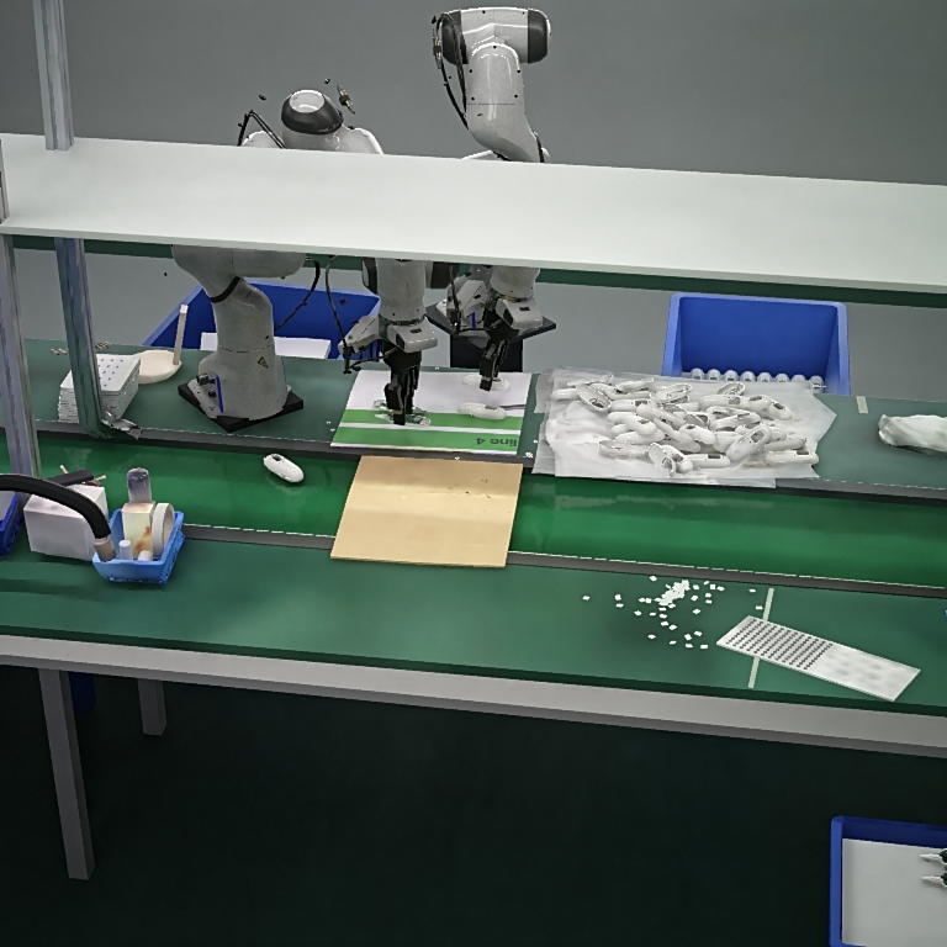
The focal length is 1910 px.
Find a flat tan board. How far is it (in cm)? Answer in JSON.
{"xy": [387, 512], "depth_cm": 343.7}
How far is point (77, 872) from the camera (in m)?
3.72
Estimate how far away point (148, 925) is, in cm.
361.8
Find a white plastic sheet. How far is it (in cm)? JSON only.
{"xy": [570, 423], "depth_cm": 370.2}
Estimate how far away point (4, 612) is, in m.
3.18
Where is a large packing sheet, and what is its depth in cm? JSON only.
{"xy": [549, 455], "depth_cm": 361.4}
